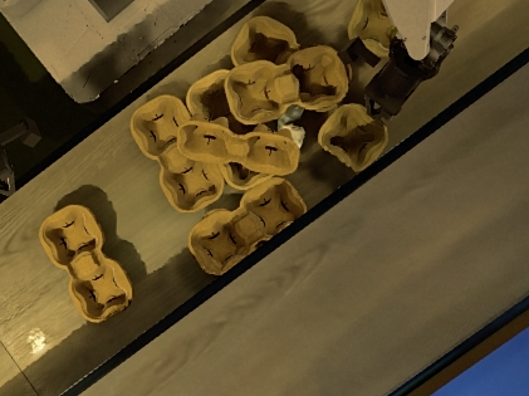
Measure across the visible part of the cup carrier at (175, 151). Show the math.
Real span ≈ 21.8 cm
Edges: (148, 101), (206, 207)
Apparent span = √((206 - 148)² + (207 - 101)²) = 121 px
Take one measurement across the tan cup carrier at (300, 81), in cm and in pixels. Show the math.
Real span ≈ 21.8 cm
Edges: (227, 99), (345, 70)
Apparent span = √((345 - 227)² + (99 - 70)²) = 122 px
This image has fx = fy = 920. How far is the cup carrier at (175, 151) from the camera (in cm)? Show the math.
Depth = focal length × real span / apparent span = 920 × 21.8 / 121 = 165.8 cm
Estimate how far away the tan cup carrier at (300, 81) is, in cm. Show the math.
Depth = focal length × real span / apparent span = 920 × 21.8 / 122 = 164.4 cm
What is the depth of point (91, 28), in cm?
228.5
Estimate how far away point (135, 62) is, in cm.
227.7
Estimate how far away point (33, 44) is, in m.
2.303
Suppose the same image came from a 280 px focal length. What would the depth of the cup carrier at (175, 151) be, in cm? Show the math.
Depth = focal length × real span / apparent span = 280 × 21.8 / 121 = 50.4 cm
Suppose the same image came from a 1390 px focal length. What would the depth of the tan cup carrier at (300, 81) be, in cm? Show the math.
Depth = focal length × real span / apparent span = 1390 × 21.8 / 122 = 248.4 cm
